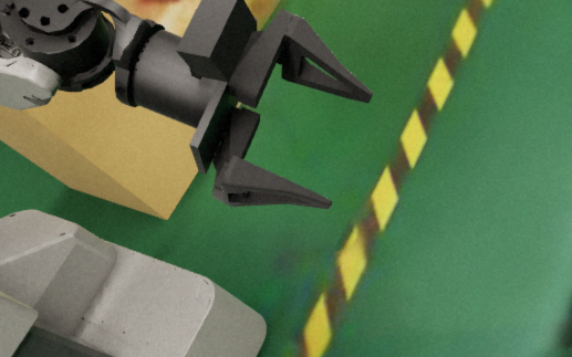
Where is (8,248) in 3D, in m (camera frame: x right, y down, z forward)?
(-0.490, 0.128, 0.998)

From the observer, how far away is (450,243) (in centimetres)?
103.8

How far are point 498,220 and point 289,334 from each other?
19.30 inches

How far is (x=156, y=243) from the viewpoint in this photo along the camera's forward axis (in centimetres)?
144.4

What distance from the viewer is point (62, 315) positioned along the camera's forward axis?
101.9 cm

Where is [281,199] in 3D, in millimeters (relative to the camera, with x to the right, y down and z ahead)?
(-2, 16, 390)

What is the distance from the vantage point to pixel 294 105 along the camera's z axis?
149.8cm

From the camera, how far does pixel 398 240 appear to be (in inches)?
43.29

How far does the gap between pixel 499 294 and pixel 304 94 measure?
801 mm

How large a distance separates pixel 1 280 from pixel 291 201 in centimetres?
76.2

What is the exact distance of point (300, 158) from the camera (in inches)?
54.02

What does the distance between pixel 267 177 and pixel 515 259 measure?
76.4cm

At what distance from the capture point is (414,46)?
4.617 ft

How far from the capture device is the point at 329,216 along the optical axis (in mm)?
1224

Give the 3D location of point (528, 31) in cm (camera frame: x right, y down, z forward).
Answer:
(58.8, -35.5, 125.4)

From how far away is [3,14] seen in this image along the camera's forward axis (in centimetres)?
37.5
